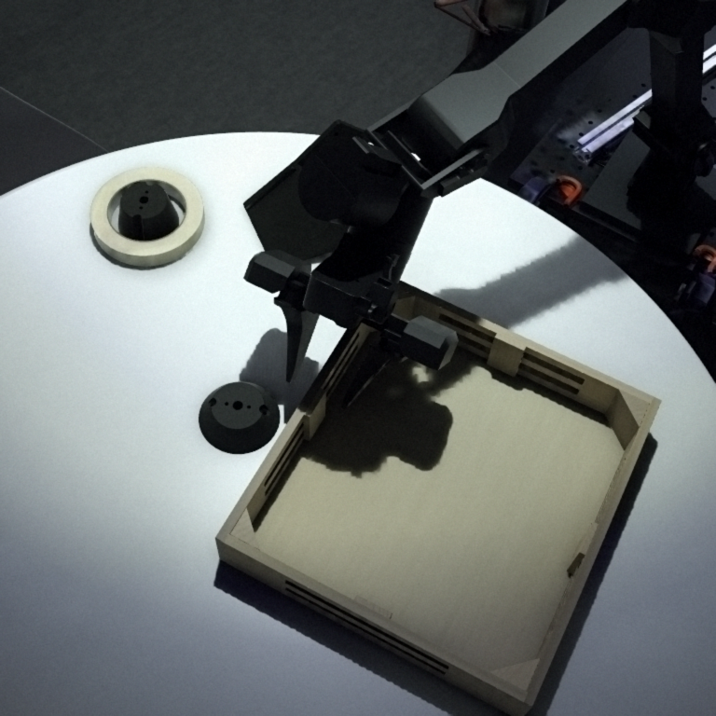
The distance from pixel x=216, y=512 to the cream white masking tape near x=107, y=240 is 0.30 meters.
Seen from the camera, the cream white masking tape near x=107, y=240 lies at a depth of 1.01 meters.
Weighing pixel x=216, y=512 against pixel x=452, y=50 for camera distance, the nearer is pixel x=216, y=512.
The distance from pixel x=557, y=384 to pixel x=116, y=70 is 1.98 meters.
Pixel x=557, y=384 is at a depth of 0.96 meters.
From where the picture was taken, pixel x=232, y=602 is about 0.86 meters away.
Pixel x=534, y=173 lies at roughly 1.27 meters from the camera.
